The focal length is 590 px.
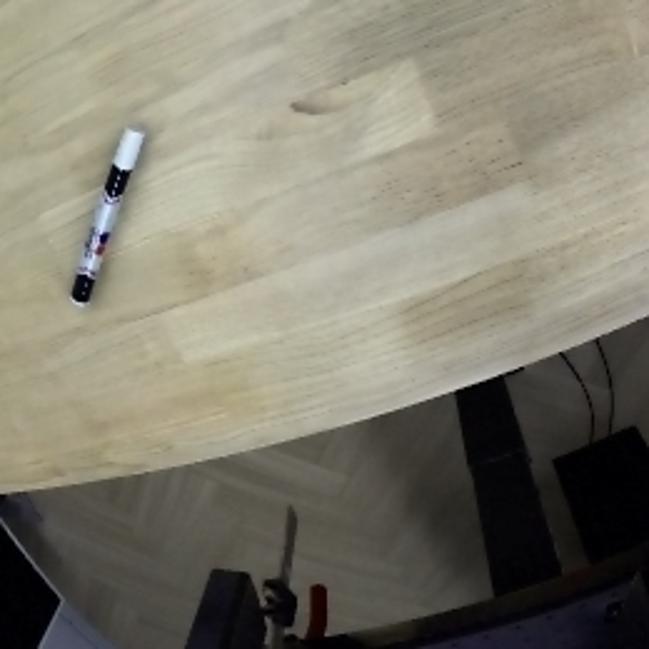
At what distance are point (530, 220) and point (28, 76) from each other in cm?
36.7

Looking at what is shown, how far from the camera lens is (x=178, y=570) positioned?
1.708m

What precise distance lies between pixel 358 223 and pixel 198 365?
17.1 cm

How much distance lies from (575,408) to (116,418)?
108.8 centimetres

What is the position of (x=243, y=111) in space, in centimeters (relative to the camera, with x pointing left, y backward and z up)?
(5.4, -35.5, 13.3)

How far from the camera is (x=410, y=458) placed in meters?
1.379

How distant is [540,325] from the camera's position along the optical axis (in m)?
0.407

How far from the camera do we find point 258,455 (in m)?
1.420

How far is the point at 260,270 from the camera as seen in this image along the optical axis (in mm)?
407

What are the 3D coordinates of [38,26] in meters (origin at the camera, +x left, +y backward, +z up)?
(0.209, -0.341, 0.190)

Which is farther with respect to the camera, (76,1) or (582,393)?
(582,393)

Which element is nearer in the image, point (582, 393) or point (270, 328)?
point (270, 328)

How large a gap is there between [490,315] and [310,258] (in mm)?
132

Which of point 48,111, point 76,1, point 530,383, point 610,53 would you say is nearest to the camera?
point 610,53

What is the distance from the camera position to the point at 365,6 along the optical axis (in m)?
0.315

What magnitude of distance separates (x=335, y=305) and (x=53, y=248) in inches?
8.64

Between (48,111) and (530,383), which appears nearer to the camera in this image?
(48,111)

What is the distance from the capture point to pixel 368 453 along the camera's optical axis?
138.1 cm

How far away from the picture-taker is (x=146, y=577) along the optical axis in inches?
69.19

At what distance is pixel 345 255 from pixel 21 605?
5.522ft

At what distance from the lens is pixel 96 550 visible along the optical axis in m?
1.724

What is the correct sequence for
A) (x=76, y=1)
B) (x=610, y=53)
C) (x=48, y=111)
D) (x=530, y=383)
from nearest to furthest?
(x=610, y=53), (x=76, y=1), (x=48, y=111), (x=530, y=383)

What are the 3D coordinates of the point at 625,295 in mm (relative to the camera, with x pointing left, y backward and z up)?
(-217, -390, 13)
